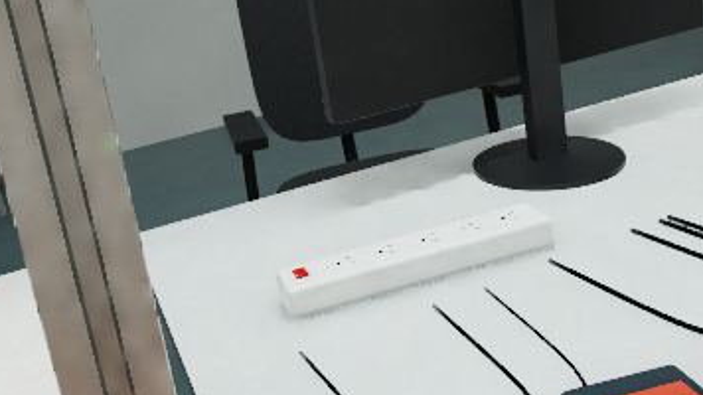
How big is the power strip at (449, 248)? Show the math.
Real size: about 30.4 cm
Opposite edges: (280, 295), (552, 221)
Size in the image = sqrt((552 - 280)^2 + (295 - 221)^2) = 282 px
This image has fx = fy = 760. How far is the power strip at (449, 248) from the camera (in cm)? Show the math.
Depth = focal length * real size / size in the image = 760 * 30.4 / 282 = 81.9 cm
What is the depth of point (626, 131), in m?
1.13
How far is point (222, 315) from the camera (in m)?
0.81
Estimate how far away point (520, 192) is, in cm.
98.0
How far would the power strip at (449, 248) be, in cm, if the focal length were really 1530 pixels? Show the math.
Depth = focal length * real size / size in the image = 1530 * 30.4 / 282 = 164.9 cm
